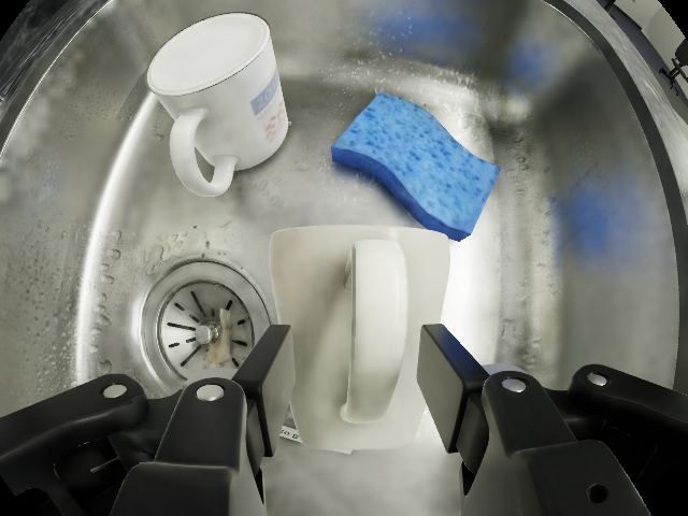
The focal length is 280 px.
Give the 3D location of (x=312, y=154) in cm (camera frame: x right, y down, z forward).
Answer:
(-2.5, -8.2, 21.1)

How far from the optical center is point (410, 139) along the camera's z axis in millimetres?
190

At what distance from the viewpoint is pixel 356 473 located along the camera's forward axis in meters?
0.165

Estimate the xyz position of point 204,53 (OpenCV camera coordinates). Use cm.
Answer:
(-8.3, -12.3, 12.2)

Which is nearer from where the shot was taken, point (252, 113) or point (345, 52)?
point (252, 113)

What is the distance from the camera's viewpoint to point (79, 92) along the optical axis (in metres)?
0.122

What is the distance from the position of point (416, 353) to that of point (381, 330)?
0.169 ft

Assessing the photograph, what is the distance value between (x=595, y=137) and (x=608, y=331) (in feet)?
0.435

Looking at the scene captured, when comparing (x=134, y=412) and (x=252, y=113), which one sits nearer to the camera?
(x=134, y=412)

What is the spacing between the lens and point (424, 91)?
0.225 m

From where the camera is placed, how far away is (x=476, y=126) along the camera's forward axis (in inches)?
8.81

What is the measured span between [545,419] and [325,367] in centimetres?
9.1

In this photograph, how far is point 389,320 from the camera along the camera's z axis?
2.74 inches

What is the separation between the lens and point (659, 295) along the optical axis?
0.079 metres

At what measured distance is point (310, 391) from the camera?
0.367 ft

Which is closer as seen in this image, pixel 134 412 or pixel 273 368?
pixel 134 412

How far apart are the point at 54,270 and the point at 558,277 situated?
39.0 cm
